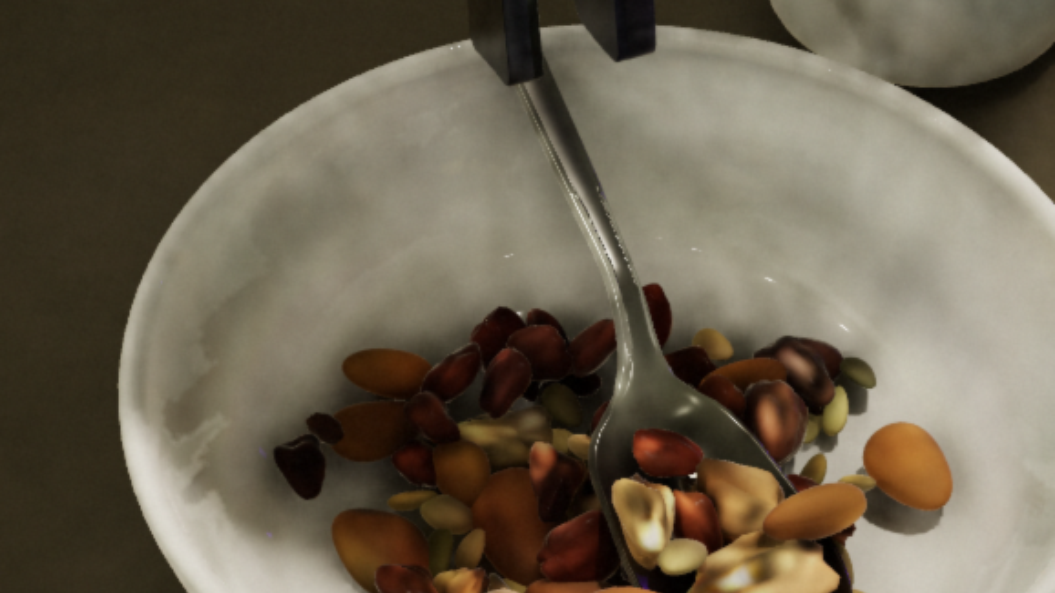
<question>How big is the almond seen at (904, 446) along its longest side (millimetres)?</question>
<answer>19mm.</answer>
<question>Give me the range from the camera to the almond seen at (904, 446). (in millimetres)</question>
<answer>352mm.</answer>
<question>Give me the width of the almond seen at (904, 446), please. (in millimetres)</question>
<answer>13mm.</answer>
